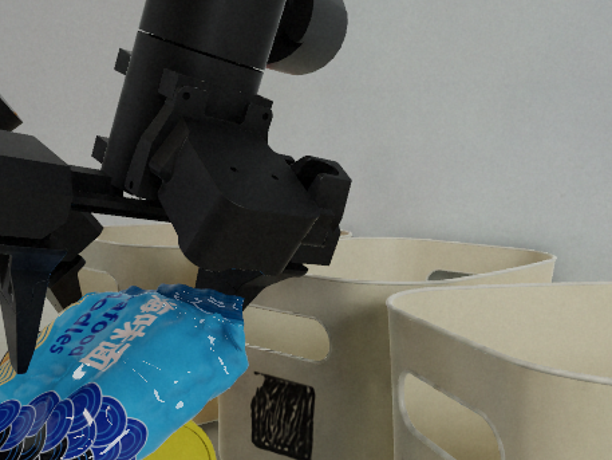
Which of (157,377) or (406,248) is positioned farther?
(406,248)

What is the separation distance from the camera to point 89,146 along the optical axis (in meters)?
1.078

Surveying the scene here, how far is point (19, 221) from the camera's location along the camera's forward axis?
0.267 meters

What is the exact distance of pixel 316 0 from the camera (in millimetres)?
349

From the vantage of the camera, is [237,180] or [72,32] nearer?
[237,180]

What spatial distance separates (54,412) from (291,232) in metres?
0.130

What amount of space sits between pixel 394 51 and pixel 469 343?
0.485 m

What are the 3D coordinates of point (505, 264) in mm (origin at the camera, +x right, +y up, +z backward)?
(164, -29, -600)

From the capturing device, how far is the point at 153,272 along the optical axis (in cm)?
53.7

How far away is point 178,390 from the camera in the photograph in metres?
0.312

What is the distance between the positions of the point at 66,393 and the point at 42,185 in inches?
4.01

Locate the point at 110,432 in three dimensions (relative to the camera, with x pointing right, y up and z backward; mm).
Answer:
(-78, -81, -292)

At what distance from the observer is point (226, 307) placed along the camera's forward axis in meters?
0.326

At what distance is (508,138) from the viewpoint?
2.028ft

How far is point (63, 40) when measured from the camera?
112.3 centimetres

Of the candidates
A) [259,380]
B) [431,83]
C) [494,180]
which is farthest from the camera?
[431,83]

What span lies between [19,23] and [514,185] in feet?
3.098
